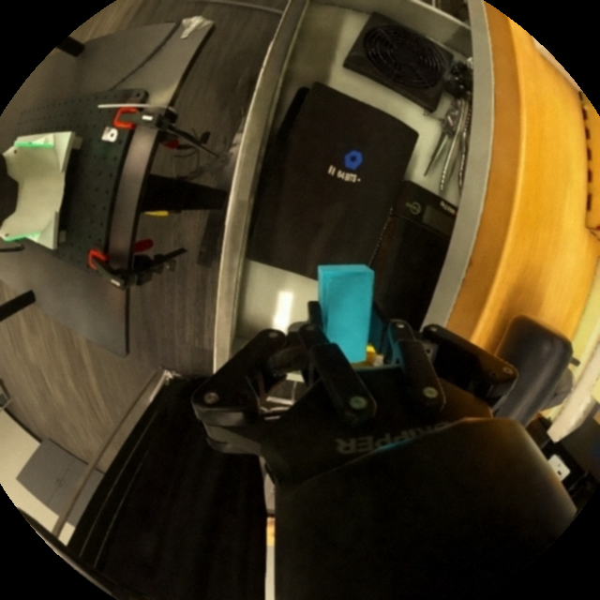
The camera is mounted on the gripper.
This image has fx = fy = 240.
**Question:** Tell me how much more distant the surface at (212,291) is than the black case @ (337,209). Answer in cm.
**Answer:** approximately 91.1 centimetres

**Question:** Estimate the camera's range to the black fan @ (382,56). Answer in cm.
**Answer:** approximately 18.1 centimetres

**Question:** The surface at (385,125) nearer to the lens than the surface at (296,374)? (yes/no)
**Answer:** yes

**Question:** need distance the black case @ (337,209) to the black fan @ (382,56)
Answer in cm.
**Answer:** approximately 23.0 centimetres

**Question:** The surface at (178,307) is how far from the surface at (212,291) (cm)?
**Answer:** approximately 22.5 centimetres

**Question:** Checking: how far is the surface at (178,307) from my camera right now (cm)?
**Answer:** approximately 116.6 centimetres

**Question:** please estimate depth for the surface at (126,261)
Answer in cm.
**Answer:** approximately 30.4 centimetres

